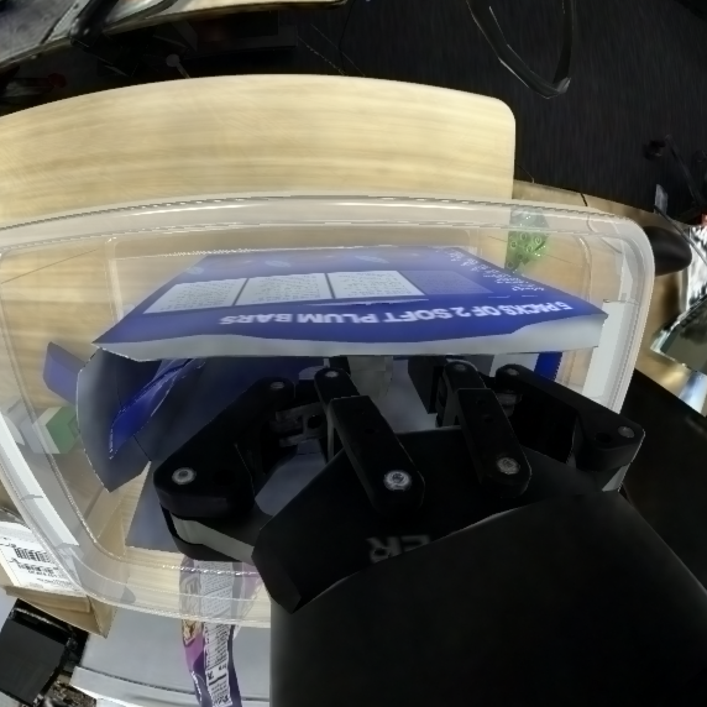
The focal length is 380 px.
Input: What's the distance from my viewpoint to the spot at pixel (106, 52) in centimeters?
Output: 21.7 cm from the camera.
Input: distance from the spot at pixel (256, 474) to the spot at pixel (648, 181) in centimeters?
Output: Straight line: 173.2 cm.
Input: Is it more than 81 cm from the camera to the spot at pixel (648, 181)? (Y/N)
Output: Y
